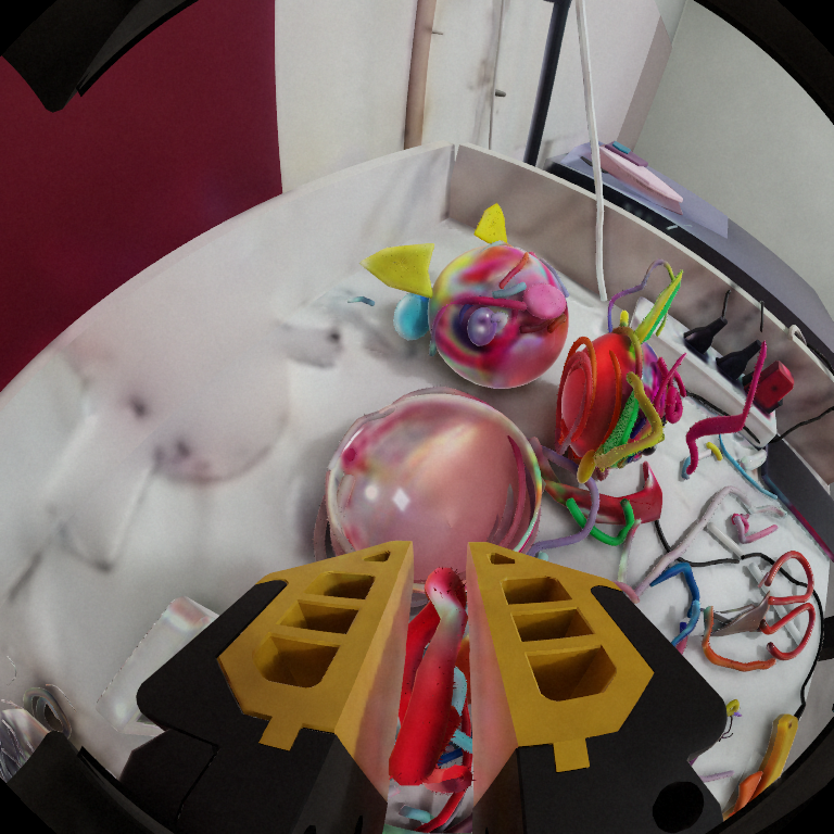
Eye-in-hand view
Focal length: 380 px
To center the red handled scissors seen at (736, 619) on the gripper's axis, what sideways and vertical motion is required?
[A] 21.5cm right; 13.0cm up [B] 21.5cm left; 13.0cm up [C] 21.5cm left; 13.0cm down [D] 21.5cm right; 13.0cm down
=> [D] 21.5cm right; 13.0cm down
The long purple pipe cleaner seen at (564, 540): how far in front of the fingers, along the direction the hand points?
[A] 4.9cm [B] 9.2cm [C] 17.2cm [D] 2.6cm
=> [B] 9.2cm
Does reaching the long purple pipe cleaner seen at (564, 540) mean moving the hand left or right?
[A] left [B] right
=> [B] right
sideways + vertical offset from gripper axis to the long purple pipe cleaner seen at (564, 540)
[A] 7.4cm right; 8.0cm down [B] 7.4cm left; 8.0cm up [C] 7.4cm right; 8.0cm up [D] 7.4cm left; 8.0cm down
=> [A] 7.4cm right; 8.0cm down
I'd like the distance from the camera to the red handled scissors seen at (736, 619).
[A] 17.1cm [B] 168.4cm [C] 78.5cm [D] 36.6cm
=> [A] 17.1cm
